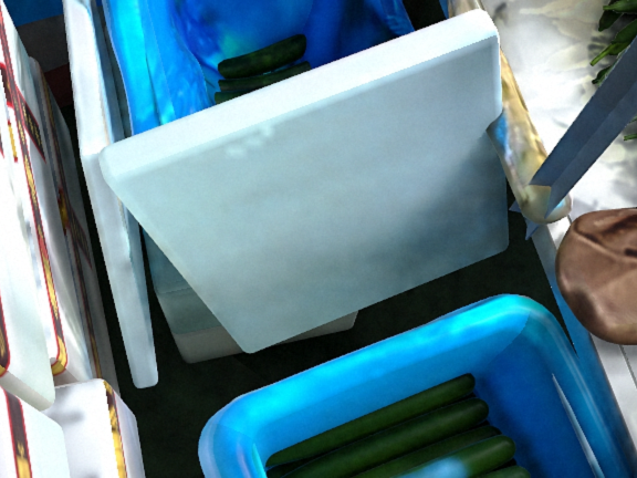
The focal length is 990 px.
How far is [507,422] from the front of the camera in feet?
3.457

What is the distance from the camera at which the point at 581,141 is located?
83.1cm

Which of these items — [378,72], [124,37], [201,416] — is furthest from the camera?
[201,416]

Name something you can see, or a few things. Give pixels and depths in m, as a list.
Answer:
- cucumber (257, 61): 1.320 m
- white foam lid (372, 180): 0.998 m

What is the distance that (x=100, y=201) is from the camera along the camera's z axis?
1.022m

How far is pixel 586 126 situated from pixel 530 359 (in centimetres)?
25.8

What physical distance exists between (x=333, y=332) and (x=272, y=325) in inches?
21.49

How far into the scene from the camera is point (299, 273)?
43.94 inches

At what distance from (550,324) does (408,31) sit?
1.301 feet

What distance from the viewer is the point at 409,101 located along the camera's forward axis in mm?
900

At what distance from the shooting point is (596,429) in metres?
0.915

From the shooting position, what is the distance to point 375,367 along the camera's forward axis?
0.919 metres

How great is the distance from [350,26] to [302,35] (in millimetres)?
127

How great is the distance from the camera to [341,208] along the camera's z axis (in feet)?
3.361

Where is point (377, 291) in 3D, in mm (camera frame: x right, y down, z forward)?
(73, 65, 1225)

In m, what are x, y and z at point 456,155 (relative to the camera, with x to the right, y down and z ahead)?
(0.140, -0.085, 1.009)

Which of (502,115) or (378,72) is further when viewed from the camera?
(502,115)
